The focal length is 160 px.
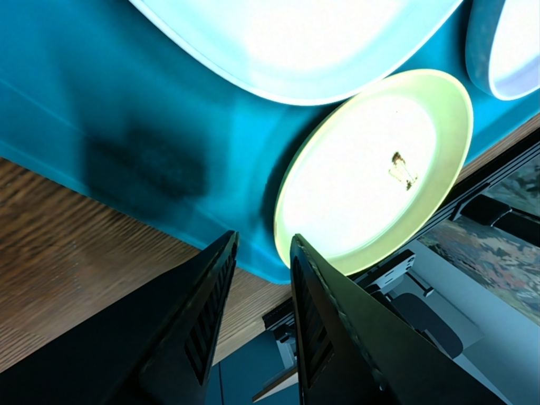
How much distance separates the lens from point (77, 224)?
9.4 centimetres

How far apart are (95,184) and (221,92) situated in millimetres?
71

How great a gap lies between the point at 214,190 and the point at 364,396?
0.11 metres

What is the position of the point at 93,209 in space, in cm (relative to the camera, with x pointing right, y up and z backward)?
(-10.0, -0.4, -9.3)

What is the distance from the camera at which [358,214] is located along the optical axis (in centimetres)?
16.9

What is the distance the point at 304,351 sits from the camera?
6.6 cm

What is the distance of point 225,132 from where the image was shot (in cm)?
9.2

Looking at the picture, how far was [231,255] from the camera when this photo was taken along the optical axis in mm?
89

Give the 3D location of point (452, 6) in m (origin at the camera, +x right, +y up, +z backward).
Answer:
(0.088, 0.095, -0.079)

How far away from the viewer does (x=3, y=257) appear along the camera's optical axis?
90 mm

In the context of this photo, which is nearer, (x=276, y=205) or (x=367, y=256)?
(x=276, y=205)

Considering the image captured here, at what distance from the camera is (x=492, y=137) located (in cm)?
18.3

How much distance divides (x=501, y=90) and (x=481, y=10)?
0.09 metres

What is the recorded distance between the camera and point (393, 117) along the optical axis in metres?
0.12

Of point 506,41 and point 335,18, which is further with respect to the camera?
point 506,41

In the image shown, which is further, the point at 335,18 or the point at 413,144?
the point at 413,144

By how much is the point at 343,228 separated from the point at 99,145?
191 mm

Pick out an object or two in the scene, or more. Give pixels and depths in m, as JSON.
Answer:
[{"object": "yellow plate", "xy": [425, 126], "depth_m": 0.137}]
